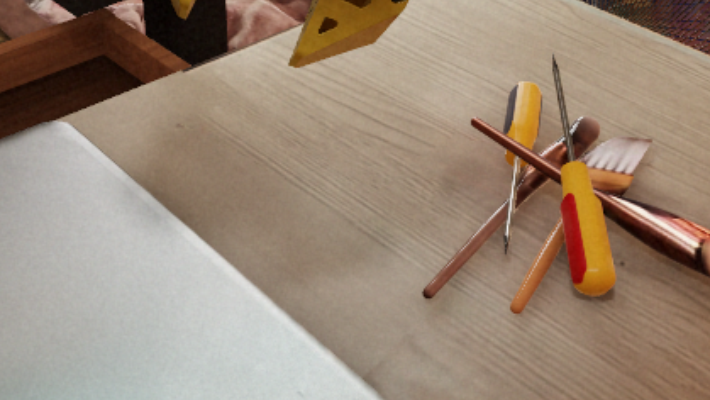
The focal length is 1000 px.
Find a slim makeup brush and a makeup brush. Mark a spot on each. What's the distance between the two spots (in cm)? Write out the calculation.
Slim makeup brush: at (475, 244), depth: about 41.1 cm
Makeup brush: at (692, 243), depth: about 39.9 cm
Gap in the image plane: about 8.4 cm
Depth gap = 41.1 - 39.9 = 1.2 cm
Straight-line distance = sqrt(gap in the image plane^2 + depth gap^2) = sqrt(8.4^2 + 1.2^2) = 8.5 cm
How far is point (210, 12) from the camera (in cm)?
69.3
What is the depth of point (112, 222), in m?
0.40
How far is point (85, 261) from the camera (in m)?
0.38
